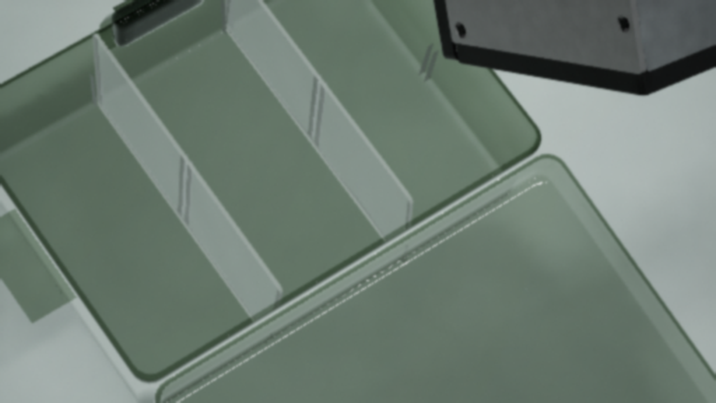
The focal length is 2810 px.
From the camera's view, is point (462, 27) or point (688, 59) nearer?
point (688, 59)

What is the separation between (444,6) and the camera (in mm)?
766

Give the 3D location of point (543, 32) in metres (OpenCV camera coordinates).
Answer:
(0.048, -0.044, 0.734)

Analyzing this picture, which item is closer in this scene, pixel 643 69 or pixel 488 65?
pixel 643 69

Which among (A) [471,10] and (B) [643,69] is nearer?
(B) [643,69]

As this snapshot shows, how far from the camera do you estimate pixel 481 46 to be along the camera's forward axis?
0.758 meters

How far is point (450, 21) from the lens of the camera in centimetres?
76.6

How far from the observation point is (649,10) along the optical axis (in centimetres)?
70.6

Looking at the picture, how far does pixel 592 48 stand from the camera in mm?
720

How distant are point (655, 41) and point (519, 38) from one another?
0.047 m

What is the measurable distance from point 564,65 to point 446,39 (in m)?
0.049

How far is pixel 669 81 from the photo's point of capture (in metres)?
0.714

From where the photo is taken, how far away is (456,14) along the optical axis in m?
0.762

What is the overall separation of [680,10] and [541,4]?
1.53 inches

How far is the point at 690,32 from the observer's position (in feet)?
2.347

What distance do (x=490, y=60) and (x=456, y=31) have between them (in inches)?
0.58

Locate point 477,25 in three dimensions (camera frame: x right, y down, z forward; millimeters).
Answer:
(32, -47, 756)

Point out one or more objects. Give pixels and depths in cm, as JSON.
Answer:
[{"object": "clear long divider", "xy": [120, 91], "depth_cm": 95.2}]
